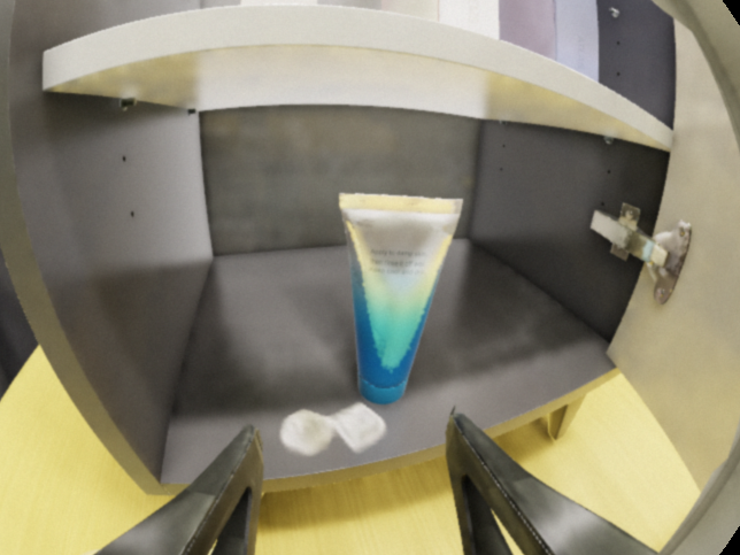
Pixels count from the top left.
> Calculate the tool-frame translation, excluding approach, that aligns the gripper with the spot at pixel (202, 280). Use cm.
Left: 15.3cm, then down: 5.4cm
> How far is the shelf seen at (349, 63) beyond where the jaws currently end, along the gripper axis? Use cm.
6.8cm
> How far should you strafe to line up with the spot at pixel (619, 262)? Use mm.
Right: 245mm
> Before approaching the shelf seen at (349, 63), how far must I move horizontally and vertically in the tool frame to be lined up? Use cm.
Left: 0.1cm, then up: 11.4cm
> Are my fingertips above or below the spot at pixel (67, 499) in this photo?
Above
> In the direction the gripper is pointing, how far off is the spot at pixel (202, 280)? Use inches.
8.8in
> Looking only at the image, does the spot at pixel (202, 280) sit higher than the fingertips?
Yes
